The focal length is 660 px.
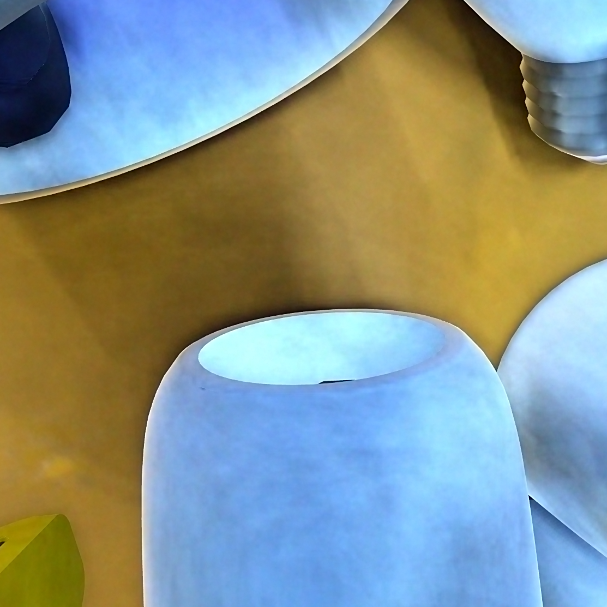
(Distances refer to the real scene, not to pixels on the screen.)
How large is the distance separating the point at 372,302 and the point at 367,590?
6.7 centimetres

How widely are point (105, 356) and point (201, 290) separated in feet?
0.074

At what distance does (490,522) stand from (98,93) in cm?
8.7

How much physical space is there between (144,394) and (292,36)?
0.073 m

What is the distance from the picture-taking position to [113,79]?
10.7 centimetres

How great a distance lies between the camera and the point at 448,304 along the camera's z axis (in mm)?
141

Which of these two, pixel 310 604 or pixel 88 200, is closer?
pixel 310 604

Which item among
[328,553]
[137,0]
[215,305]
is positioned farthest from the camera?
[215,305]

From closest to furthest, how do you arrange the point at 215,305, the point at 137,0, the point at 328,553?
1. the point at 328,553
2. the point at 137,0
3. the point at 215,305

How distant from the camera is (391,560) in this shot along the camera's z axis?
8.0cm

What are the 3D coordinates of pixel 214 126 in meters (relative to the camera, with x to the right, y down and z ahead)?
(-0.015, -0.029, 0.109)

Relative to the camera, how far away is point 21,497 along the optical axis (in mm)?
133

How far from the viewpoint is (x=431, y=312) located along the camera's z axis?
140mm

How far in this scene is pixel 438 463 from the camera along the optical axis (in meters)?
0.083

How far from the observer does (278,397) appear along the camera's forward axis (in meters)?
0.084

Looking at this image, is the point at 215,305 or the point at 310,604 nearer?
the point at 310,604

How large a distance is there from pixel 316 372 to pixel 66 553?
0.060 meters

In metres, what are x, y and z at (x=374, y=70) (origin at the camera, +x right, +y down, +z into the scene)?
(0.013, -0.044, 0.122)

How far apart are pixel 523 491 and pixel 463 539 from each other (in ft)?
0.058

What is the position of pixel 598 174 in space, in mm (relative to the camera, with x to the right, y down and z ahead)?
(63, -27, 139)

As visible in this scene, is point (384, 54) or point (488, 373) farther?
point (384, 54)

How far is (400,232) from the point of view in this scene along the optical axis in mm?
133

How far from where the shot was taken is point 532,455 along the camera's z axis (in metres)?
0.138
